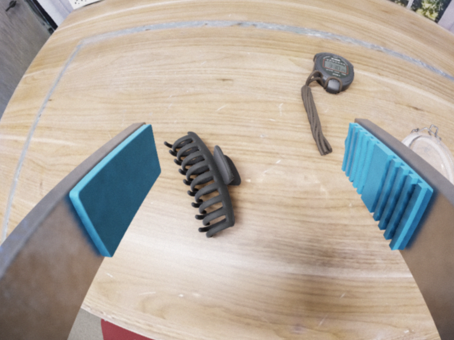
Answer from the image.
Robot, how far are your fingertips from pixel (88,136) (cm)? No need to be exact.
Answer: Close to 29 cm.
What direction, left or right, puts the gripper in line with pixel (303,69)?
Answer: Pretty sure it's right.
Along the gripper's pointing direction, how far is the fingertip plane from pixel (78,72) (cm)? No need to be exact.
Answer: It's 28 cm.
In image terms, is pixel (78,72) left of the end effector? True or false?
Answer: True
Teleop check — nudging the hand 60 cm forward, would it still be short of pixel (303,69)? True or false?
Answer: False
